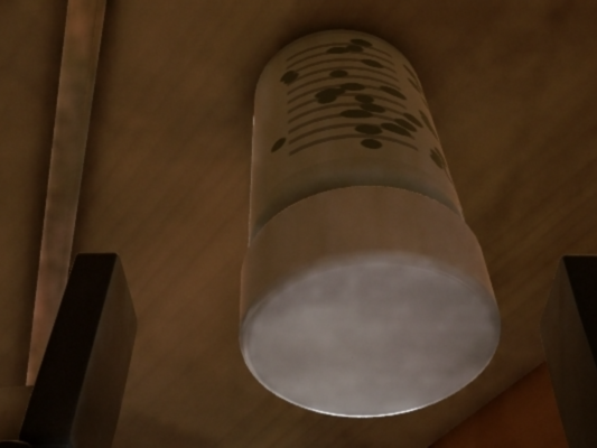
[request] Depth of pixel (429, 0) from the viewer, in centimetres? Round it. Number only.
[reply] 17
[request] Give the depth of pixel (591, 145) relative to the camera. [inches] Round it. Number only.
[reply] 7
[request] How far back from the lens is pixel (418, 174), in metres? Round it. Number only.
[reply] 0.13
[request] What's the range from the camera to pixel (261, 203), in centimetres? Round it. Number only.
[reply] 13
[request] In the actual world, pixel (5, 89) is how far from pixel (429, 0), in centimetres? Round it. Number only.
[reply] 10
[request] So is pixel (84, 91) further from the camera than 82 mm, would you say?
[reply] yes
